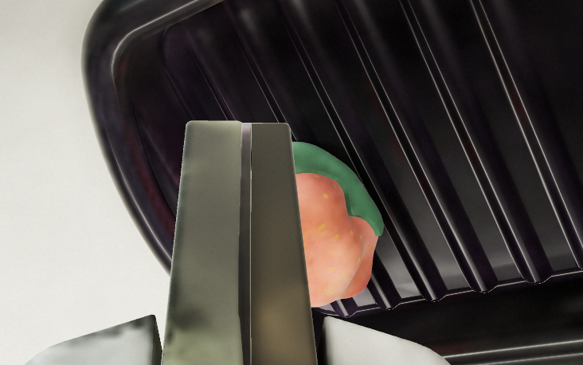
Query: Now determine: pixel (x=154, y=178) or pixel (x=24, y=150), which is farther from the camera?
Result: pixel (x=24, y=150)
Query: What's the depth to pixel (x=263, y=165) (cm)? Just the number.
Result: 7.4
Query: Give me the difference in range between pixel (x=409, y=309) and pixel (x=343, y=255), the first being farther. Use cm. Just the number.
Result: 4.7
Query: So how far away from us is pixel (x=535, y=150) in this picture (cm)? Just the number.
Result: 21.3
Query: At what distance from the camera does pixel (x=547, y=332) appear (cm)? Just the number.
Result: 21.4
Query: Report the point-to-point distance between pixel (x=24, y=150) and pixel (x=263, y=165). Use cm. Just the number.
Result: 23.9
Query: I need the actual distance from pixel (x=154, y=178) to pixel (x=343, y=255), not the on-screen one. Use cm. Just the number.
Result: 6.9
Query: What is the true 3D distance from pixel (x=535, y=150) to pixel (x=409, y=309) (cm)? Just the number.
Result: 7.3
